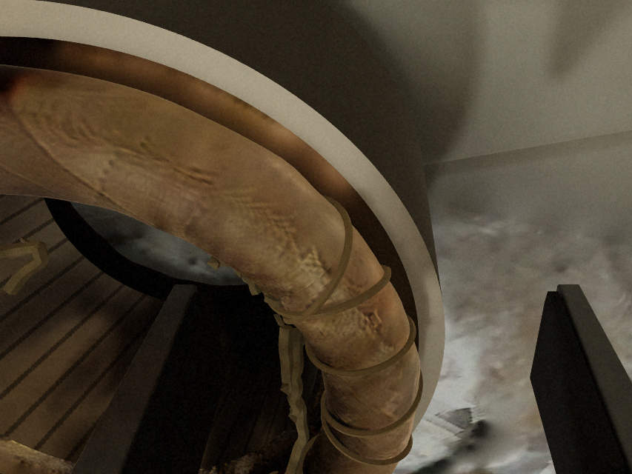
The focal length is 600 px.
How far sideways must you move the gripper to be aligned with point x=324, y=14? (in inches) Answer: Best guess: 0.5 in left.
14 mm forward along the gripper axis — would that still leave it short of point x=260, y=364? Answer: Yes
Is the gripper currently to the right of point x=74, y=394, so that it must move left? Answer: Yes
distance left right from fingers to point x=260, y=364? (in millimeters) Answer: Just about 34 mm left.
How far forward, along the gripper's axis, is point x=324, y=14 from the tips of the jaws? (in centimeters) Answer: Close to 5.6 cm.
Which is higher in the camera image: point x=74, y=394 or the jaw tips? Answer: The jaw tips are higher in the camera image.
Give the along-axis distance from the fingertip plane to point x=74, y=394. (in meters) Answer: Point x=74, y=394 is 0.019 m ahead.
